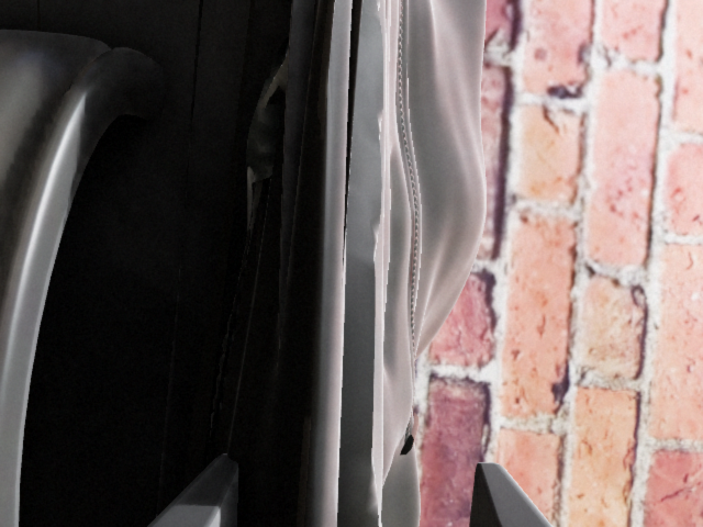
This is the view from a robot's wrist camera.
Query: What's the camera depth reading for point (x=113, y=186)?
A. 423 millimetres
B. 214 millimetres
C. 835 millimetres
D. 108 millimetres
Result: D
Query: Between point (x=394, y=440) and point (x=497, y=380), which is at greater depth?
A. point (x=394, y=440)
B. point (x=497, y=380)
Result: B
Query: Estimate depth: point (x=210, y=221).
A. 34 millimetres
B. 63 millimetres
C. 117 millimetres
D. 18 millimetres
Result: C
Query: what is distance of point (x=605, y=169) to the camera
A. 784 millimetres
B. 495 millimetres
Result: A
